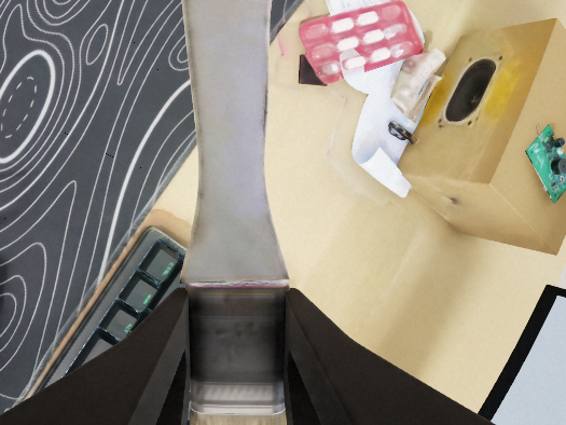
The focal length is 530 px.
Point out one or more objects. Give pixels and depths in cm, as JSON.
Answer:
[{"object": "brown box", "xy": [500, 79], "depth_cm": 38.0}, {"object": "white paper", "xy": [367, 151], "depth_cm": 42.2}, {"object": "paint brush", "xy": [222, 21], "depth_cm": 10.5}, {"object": "red blister pack", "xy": [396, 25], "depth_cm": 41.7}]

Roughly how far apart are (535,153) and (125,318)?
0.304 m

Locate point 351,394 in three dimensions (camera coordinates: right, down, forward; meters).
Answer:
(0.009, 0.023, 0.065)

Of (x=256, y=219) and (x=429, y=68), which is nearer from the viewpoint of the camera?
(x=256, y=219)

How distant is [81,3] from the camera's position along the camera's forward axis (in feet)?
1.034

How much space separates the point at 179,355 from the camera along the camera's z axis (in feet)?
0.313

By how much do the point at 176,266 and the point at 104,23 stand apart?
17.0 cm

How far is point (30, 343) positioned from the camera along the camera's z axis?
1.079 ft

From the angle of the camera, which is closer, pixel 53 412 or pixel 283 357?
pixel 53 412

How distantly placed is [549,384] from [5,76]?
0.404 m

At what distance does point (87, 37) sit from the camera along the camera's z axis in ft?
1.051

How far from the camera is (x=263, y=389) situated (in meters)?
0.115

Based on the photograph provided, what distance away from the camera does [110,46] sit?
12.91 inches

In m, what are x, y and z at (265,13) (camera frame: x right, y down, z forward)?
(-0.003, -0.041, 0.105)

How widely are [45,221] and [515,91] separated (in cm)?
34.2

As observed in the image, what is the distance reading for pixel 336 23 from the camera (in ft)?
1.284

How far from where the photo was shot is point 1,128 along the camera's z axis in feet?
0.999

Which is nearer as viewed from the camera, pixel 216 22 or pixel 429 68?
pixel 216 22
